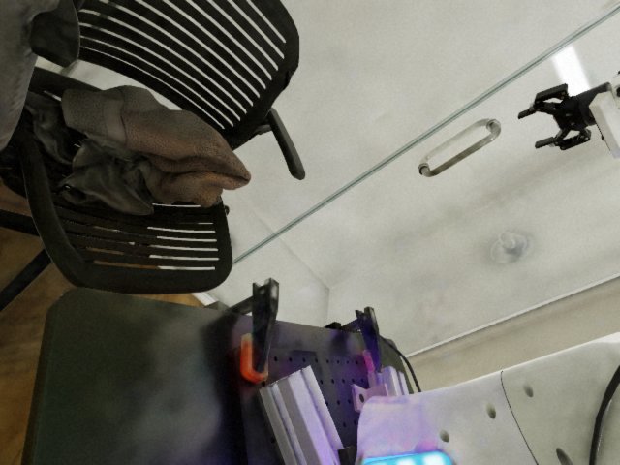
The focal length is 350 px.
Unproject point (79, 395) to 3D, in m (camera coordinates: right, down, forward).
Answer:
(-0.156, 0.111, 0.236)

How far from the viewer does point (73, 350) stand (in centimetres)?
24.6

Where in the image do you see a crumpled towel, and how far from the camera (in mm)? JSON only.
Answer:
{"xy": [95, 175], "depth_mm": 627}

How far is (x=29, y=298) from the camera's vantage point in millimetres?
899

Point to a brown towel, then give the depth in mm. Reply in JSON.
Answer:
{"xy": [176, 165], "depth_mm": 697}

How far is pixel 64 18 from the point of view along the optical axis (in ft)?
1.383

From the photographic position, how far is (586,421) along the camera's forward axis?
0.249m

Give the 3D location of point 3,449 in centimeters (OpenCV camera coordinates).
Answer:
(-64.1, 45.2, 72.6)

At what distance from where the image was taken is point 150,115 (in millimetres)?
690

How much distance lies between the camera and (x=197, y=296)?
133.2 cm

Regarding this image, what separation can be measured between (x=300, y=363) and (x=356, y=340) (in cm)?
18.5

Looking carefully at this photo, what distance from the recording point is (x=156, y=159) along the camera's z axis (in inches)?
26.63

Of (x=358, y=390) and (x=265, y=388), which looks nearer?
(x=265, y=388)

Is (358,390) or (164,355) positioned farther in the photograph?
(358,390)

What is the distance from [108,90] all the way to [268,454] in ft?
2.242

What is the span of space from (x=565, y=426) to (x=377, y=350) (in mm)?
295

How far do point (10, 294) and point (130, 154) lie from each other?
415 millimetres

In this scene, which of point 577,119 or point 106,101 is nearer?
point 106,101

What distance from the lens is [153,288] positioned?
2.089 feet

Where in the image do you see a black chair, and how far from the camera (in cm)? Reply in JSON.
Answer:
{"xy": [53, 40], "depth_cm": 39.9}
